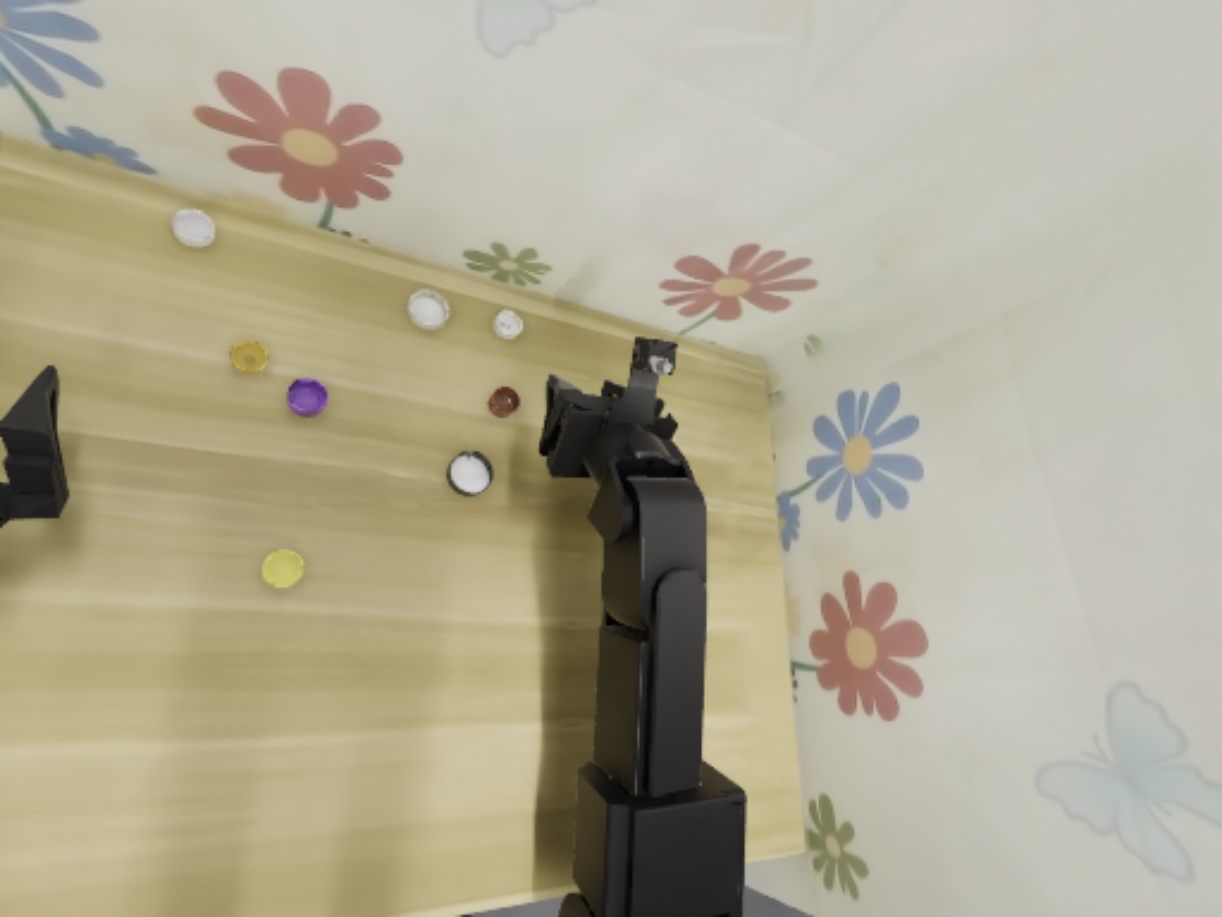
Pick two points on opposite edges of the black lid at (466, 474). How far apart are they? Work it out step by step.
Physical size ≈ 4.6 cm
Endpoints: (446, 474), (494, 474)
Size in pixels = 494 - 446 = 48 px
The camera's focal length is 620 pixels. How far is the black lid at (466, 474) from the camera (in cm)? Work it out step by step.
Depth = focal length · physical size / size in pixels = 620 · 4.6 / 48 = 59.4 cm
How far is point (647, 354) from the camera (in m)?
0.458
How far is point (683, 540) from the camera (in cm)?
44.4
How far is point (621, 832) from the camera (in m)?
0.405
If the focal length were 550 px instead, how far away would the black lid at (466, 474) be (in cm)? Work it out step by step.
Depth = focal length · physical size / size in pixels = 550 · 4.6 / 48 = 52.7 cm
